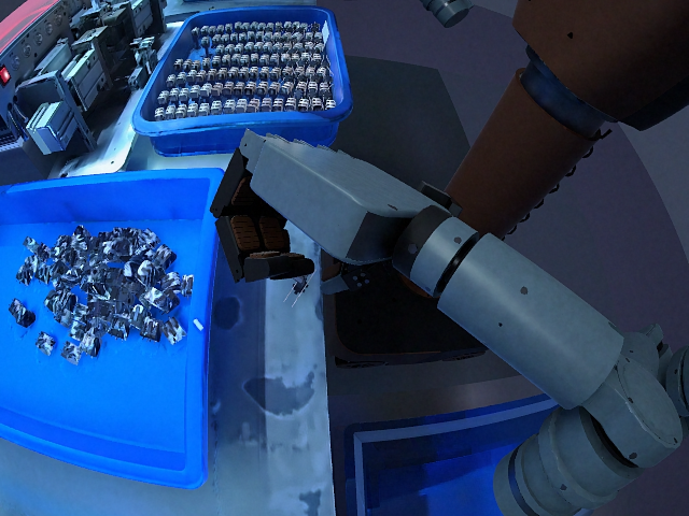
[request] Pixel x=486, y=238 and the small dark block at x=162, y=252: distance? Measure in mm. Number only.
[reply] 319
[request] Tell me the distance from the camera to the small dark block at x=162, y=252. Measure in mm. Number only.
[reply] 322
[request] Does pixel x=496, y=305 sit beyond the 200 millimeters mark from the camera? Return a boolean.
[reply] False
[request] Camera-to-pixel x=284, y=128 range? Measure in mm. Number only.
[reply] 387
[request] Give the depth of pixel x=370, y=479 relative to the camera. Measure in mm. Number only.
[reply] 552
